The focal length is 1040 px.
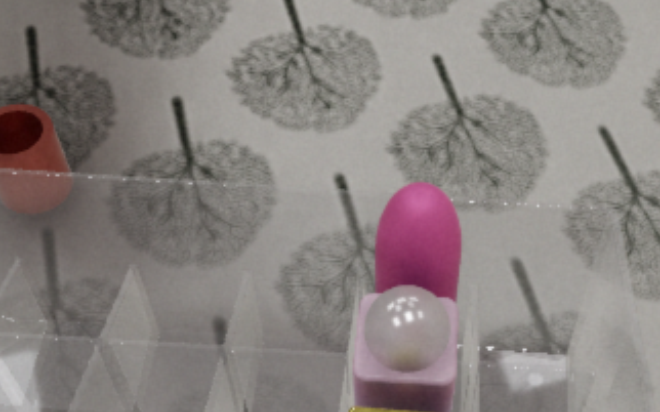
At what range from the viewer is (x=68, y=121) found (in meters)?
0.347

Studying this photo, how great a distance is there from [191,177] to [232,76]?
0.145 feet

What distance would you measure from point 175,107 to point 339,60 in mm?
57

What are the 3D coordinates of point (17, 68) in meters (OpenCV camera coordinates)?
(-0.103, -0.045, 0.363)

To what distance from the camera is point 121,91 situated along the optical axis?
1.165ft

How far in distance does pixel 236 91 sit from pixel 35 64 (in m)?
0.068

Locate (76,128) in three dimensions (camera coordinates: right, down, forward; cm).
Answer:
(-8.0, -2.5, 34.6)

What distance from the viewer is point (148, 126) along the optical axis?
0.345 metres

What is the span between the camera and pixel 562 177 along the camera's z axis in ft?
1.070

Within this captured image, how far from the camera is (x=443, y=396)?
20.6cm

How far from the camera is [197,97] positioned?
35.2 centimetres

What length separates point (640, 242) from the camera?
309 mm

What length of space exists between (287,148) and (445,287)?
121 mm

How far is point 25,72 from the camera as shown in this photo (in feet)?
1.186

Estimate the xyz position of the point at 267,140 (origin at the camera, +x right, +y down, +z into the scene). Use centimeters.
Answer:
(-2.0, -2.1, 34.0)

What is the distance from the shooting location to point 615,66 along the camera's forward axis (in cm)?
35.5
